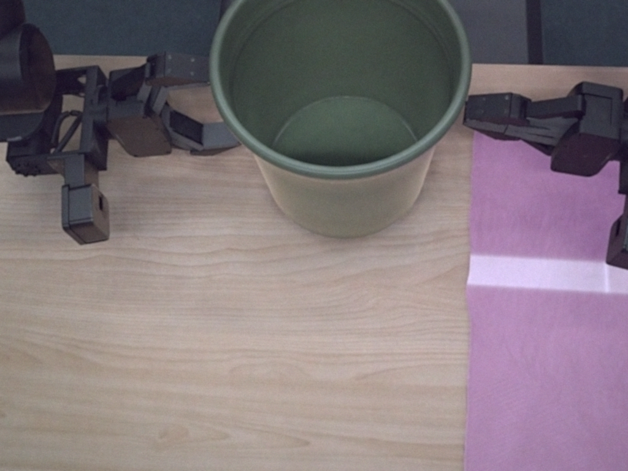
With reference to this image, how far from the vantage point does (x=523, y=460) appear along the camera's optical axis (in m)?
0.73

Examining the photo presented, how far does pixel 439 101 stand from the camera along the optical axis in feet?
2.46

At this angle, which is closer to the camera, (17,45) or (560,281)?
(17,45)

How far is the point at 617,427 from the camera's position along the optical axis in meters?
0.74

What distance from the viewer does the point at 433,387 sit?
2.509 feet

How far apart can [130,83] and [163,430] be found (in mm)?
322

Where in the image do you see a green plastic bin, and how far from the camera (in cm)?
[401,71], 80.6 cm

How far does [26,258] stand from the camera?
33.07 inches

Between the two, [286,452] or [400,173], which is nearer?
[400,173]

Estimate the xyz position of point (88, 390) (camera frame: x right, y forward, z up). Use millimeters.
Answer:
(-217, 784, -149)

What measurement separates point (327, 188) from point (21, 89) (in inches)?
10.83

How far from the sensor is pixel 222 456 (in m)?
0.75

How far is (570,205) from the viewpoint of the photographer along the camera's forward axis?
822 millimetres

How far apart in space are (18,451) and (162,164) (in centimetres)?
31.9

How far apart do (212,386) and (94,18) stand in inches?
46.38

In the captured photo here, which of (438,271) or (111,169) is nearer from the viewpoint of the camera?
(438,271)

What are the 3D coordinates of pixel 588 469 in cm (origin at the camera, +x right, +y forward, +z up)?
(24.4, 72.7, -20.8)

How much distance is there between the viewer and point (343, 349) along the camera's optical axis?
2.570 feet
